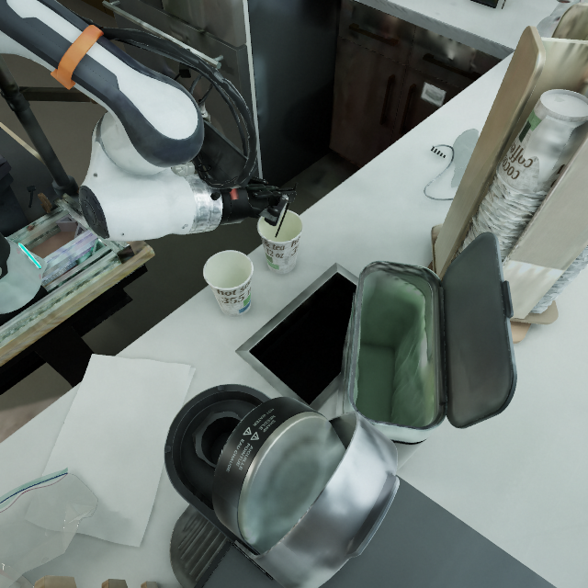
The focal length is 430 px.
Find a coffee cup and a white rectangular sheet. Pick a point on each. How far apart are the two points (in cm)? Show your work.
Coffee cup: at (235, 290), depth ≈ 74.5 cm
White rectangular sheet: at (107, 455), depth ≈ 68.4 cm
Gap in the image plane ≈ 32.9 cm
Depth gap = 74.5 - 68.4 = 6.1 cm
Straight-line distance = √(gap in the image plane² + depth gap²) = √(32.9² + 6.1²) = 33.5 cm
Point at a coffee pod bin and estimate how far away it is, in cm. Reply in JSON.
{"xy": [457, 357], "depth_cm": 51.5}
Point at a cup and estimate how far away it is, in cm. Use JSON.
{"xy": [576, 109], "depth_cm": 51.4}
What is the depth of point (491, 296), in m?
0.486
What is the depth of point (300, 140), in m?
2.177
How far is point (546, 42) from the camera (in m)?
0.506
